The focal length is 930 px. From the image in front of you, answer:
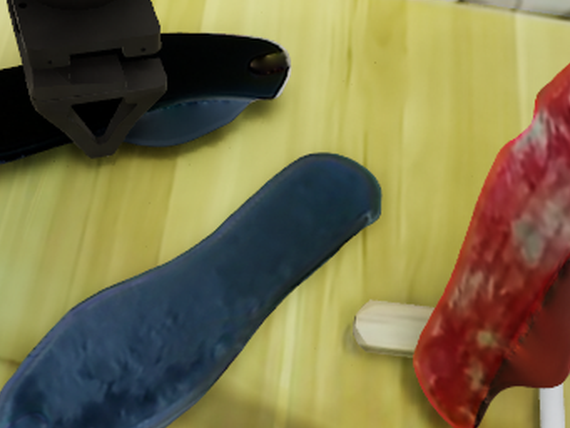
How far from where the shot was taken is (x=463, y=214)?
569 mm

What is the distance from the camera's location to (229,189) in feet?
1.85

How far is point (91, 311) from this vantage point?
50.8cm

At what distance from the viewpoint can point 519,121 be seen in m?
0.61

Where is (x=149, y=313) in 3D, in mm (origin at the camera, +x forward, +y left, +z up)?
(510, 73, -54)

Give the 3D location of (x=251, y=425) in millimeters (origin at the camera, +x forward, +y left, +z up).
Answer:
(485, 17, -110)

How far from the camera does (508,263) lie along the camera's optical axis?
37.7cm

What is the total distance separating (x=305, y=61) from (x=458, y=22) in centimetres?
11.9

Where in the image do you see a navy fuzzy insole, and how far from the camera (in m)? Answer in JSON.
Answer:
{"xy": [191, 340], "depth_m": 0.503}

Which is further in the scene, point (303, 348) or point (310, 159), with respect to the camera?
point (310, 159)

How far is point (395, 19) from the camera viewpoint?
65.5 centimetres

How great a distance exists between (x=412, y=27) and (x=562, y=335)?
0.34 metres

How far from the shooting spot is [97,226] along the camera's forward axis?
21.41 inches

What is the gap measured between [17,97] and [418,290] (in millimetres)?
256

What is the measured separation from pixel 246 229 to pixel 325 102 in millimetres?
114

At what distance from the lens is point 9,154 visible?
53.5cm
